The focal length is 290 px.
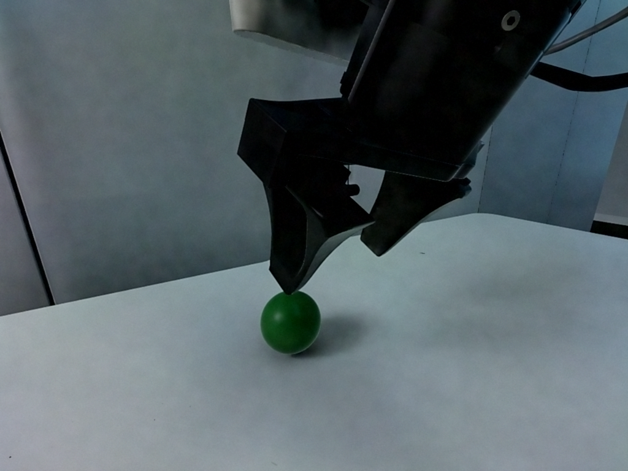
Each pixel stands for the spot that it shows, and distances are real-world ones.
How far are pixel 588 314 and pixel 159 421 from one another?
34.8 cm

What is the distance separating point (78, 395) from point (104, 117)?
10.46 inches

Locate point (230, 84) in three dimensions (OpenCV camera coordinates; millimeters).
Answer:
(-103, -186, 357)

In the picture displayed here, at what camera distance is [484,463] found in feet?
0.45

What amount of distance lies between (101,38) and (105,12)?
0.081ft

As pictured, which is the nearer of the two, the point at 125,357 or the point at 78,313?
the point at 125,357

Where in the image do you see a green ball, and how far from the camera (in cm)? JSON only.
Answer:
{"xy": [281, 327], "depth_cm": 19.0}

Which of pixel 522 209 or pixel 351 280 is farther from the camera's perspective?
pixel 522 209

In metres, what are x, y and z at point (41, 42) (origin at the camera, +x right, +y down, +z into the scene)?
(-0.251, -0.178, 0.267)

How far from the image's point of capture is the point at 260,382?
18.7cm

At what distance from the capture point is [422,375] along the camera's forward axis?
192mm

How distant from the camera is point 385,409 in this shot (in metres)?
0.17

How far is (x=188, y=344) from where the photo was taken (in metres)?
0.22

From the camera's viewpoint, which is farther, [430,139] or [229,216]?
[229,216]

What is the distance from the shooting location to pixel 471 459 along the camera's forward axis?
140 millimetres

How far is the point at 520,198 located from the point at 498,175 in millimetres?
148

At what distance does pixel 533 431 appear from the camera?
15.4 centimetres

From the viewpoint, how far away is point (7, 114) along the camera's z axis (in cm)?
26.8
